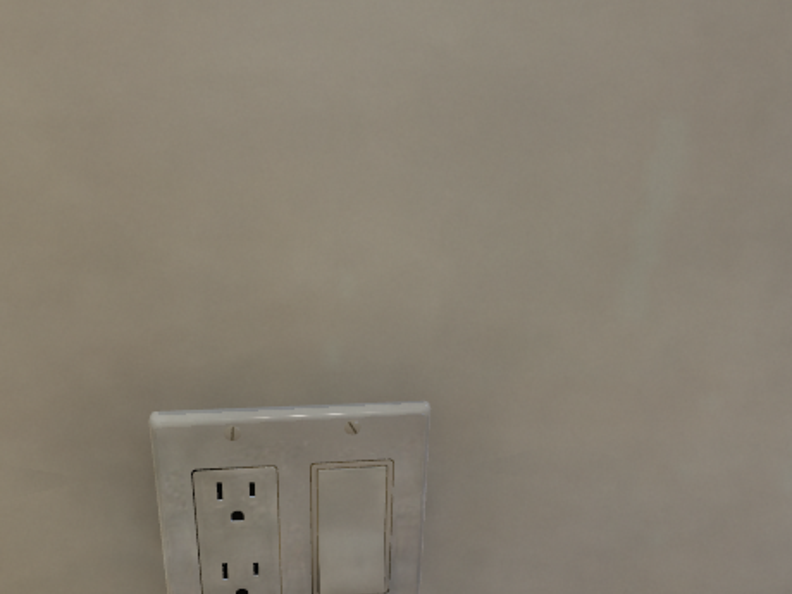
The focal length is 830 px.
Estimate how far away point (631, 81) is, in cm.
27.9
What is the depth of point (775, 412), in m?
0.34
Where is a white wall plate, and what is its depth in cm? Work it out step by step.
Location: (257, 558)
Edges: (160, 527), (424, 517)
Size in the image = sqrt((424 - 160)^2 + (527 - 517)^2) = 264 px
True size: about 10.7 cm
Depth = focal length * true size / size in the image = 830 * 10.7 / 264 = 33.6 cm
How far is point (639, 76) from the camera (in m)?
0.28
